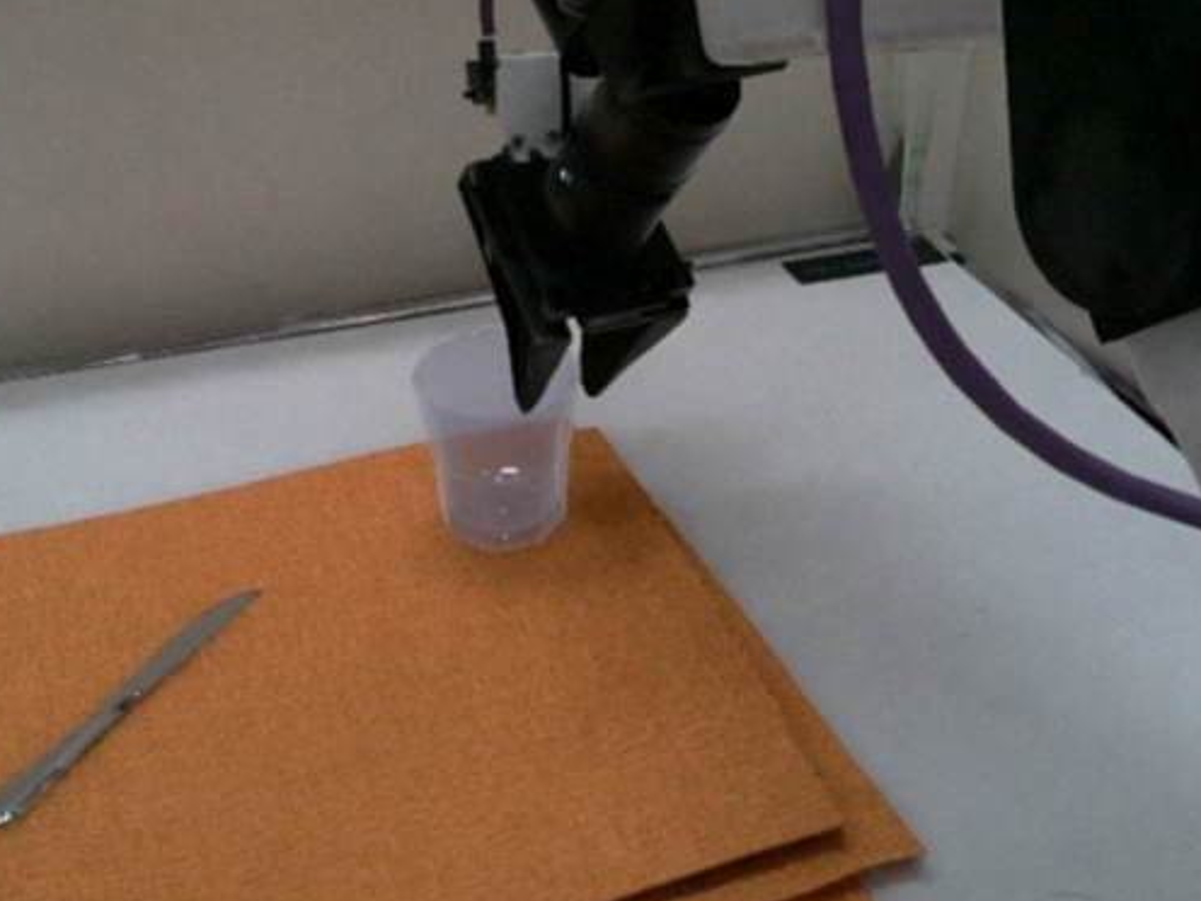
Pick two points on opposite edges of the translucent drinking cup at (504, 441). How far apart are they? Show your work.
True span ≈ 7.2 cm
Endpoints: (426, 433), (568, 448)
Span in the image = √((568 - 426)² + (448 - 433)²) = 143 px
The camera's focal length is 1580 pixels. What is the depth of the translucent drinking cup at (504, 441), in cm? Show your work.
Distance from the camera = focal length × true span / span in the image = 1580 × 7.2 / 143 = 79.6 cm
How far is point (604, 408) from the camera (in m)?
0.941
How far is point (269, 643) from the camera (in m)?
0.765
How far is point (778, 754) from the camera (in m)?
0.663
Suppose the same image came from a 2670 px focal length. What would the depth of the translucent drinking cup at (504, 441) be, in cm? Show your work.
Distance from the camera = focal length × true span / span in the image = 2670 × 7.2 / 143 = 134.4 cm
